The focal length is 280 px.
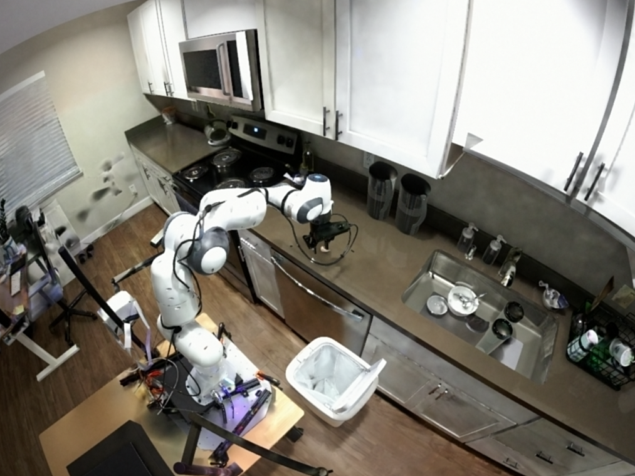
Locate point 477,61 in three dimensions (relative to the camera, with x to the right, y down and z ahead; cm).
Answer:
(45.0, -49.6, 60.0)

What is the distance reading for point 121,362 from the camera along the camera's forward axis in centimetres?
171.0

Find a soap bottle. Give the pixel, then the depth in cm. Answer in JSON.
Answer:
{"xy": [490, 255], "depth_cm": 116.5}

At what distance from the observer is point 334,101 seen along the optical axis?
1026mm

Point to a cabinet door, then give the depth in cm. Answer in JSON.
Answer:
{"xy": [393, 65], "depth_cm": 79.0}

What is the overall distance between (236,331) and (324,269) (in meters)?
1.132

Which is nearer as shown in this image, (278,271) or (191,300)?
(191,300)

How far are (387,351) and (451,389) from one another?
1.144 feet

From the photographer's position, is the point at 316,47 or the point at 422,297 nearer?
the point at 316,47

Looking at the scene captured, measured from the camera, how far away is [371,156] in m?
1.458

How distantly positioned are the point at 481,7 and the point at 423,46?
0.226m

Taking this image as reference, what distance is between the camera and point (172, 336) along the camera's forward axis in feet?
2.345

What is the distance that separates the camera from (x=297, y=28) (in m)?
0.919

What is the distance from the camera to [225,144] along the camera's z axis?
2181 mm

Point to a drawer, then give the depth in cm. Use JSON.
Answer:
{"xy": [508, 436], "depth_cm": 90.4}

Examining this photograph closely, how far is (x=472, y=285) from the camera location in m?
1.273

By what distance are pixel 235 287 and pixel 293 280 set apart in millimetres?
1097

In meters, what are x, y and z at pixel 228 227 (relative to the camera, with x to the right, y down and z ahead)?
(-0.220, -0.026, 0.680)

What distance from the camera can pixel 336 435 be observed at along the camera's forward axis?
1434 millimetres

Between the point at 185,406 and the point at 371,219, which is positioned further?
the point at 371,219
